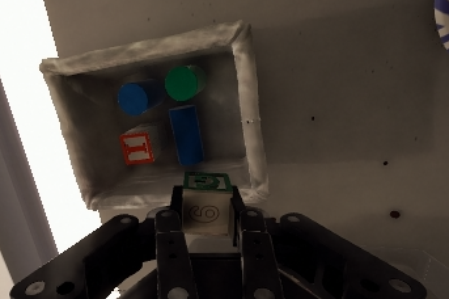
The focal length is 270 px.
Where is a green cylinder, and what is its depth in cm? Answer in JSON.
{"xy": [177, 88], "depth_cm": 23.8}
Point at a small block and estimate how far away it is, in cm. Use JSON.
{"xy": [211, 215], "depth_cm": 16.3}
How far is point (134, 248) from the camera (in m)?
0.131
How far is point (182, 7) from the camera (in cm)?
27.9
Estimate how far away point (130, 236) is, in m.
0.127
